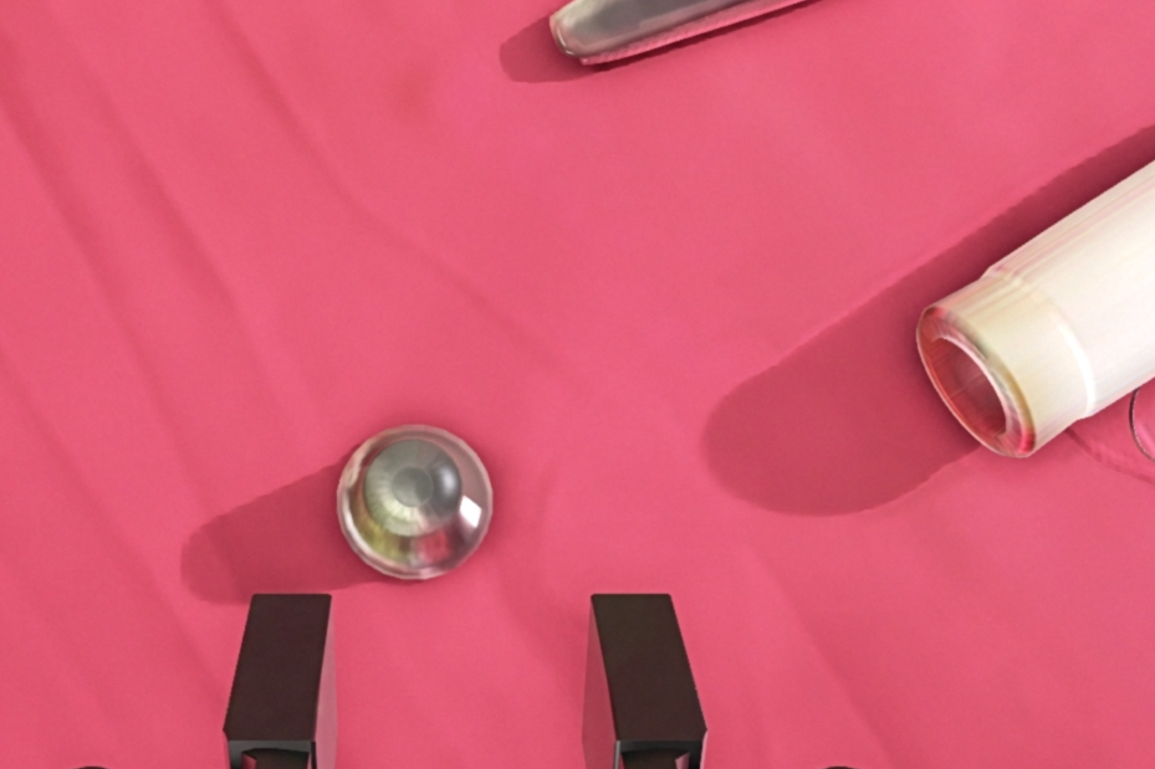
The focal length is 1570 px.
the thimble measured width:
2.0 cm.
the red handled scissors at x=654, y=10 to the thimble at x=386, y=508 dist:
7.5 cm.
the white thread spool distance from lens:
18.1 cm.
